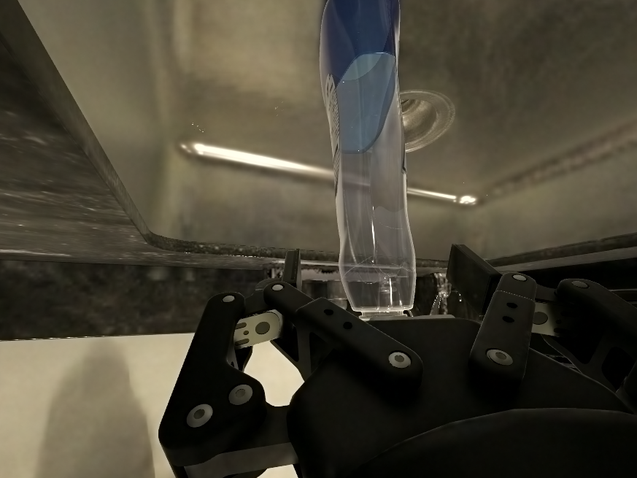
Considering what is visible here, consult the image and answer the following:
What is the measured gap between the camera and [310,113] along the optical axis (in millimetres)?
318

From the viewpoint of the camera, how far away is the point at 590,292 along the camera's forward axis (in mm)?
102

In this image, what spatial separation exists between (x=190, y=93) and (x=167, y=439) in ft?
1.00

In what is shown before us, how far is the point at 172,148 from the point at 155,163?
0.05 m

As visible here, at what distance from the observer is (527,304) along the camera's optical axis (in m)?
0.09

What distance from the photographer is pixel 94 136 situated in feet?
0.43

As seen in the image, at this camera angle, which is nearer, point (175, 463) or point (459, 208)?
point (175, 463)

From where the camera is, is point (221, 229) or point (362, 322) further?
point (221, 229)

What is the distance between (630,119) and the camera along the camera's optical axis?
332 mm

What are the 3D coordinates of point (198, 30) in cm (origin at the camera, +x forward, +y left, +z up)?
(22.0, 9.2, 15.8)

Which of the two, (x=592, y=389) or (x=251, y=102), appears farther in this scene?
(x=251, y=102)

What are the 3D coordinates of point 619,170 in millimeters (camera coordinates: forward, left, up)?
(357, -375, 84)

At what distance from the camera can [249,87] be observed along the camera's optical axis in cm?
27.7

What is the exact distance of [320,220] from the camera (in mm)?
411

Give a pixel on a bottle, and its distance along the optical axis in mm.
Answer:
[365,44], 165 mm

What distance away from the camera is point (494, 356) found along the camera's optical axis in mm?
69

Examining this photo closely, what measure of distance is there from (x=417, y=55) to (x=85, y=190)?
27.2 centimetres

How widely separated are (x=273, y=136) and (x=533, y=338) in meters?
0.58
